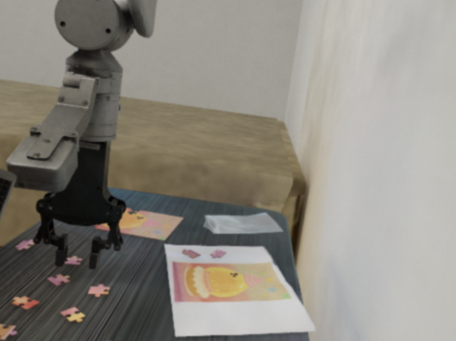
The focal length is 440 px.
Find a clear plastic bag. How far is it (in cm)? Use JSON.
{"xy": [250, 225], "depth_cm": 74.4}
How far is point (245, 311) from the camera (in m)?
0.489
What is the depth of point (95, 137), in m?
0.451
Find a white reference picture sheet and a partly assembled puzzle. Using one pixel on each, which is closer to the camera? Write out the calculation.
White reference picture sheet: at (219, 304), depth ~ 49.7 cm
Partly assembled puzzle: at (131, 222), depth ~ 69.1 cm
Depths: 49.7 < 69.1
Answer: white reference picture sheet
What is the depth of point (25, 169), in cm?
33.1
